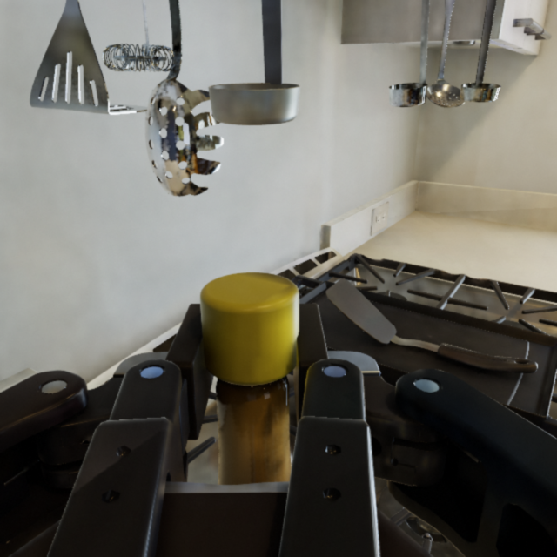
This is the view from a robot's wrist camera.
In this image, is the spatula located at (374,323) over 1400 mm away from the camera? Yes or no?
No.
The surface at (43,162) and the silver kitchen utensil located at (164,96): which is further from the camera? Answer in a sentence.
Of the surface at (43,162) and the silver kitchen utensil located at (164,96), the one farther from the camera is the surface at (43,162).
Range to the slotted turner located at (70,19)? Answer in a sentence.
The slotted turner located at (70,19) has a depth from the camera of 36.7 cm.
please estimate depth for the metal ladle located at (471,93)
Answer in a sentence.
The distance from the camera to the metal ladle located at (471,93) is 85.6 cm.
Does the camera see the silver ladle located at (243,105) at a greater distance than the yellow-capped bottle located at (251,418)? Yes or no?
Yes.
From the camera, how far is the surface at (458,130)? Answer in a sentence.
The range from the camera to the surface at (458,130) is 158.4 cm.
